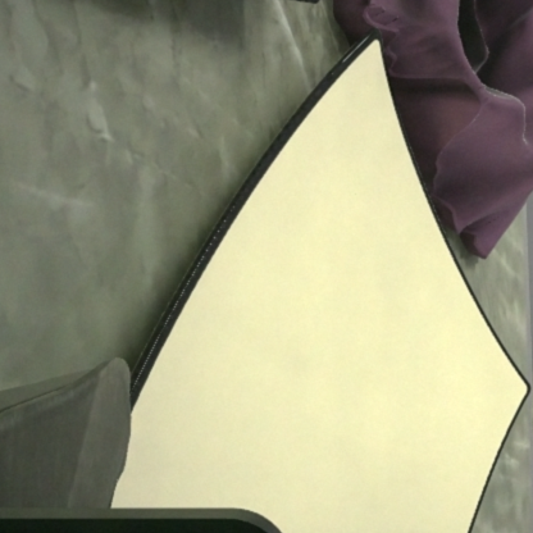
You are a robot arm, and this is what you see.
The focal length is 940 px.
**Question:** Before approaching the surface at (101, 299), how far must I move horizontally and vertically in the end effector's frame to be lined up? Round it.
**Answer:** You'd move 7 cm left and 2 cm up.

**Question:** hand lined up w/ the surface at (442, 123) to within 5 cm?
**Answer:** no

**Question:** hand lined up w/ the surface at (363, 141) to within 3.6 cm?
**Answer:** no

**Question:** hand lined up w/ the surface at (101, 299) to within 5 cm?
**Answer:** no

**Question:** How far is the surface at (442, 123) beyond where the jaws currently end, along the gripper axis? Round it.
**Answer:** Close to 25 cm.

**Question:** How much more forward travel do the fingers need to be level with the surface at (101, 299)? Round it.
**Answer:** Approx. 11 cm.

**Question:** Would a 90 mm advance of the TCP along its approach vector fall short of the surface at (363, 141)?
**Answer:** yes

